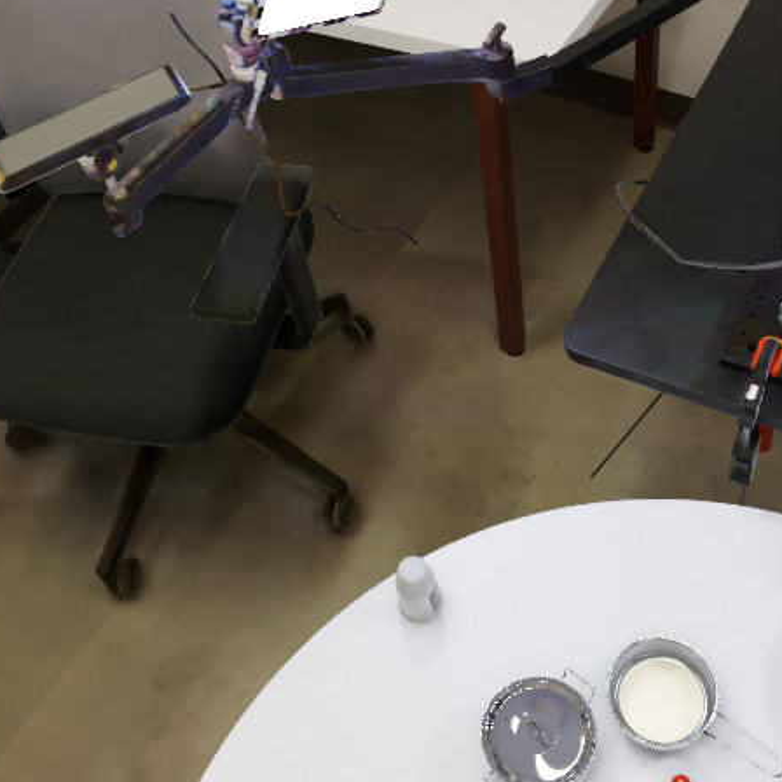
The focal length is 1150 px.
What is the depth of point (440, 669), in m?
1.080
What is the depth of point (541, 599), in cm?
111.5
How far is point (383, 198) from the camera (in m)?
2.552
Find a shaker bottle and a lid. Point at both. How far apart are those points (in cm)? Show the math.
Shaker bottle: pixel (428, 594), depth ~ 108.1 cm
Lid: pixel (552, 721), depth ~ 99.9 cm
Difference in the image plane ~ 14.0 cm
Depth difference = 108.1 - 99.9 = 8.2 cm
Straight-line distance = sqrt(difference in the image plane**2 + depth difference**2) = sqrt(14.0**2 + 8.2**2) = 16.2 cm
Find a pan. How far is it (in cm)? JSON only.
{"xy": [669, 695], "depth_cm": 104.0}
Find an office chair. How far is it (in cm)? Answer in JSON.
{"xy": [170, 320], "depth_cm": 180.6}
